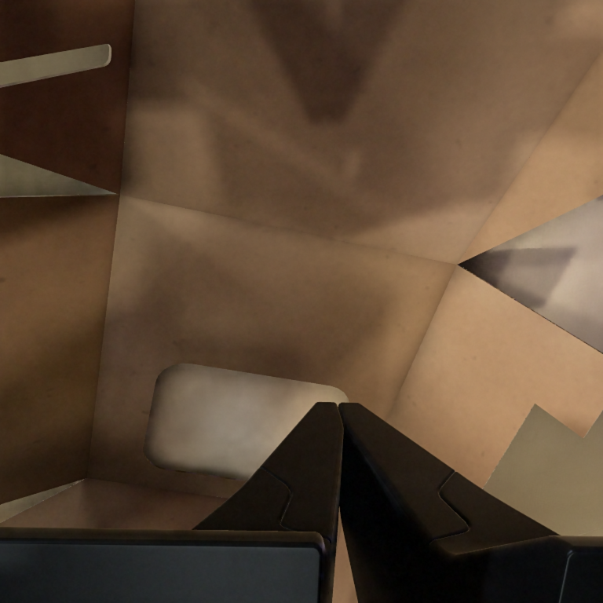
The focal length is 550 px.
Of the point at [456, 175] and the point at [564, 539], is the latter farther from the camera? Reply YES or NO. -> NO.
For the point at [476, 57] and the point at [396, 214], which is farther from the camera? -> The point at [396, 214].
Need depth of the point at [166, 188] from the camera. Measure in cm. -> About 14.4 centimetres.
am i right that the point at [370, 120] is further from camera than the point at [93, 506]
Reply YES or NO. -> NO.
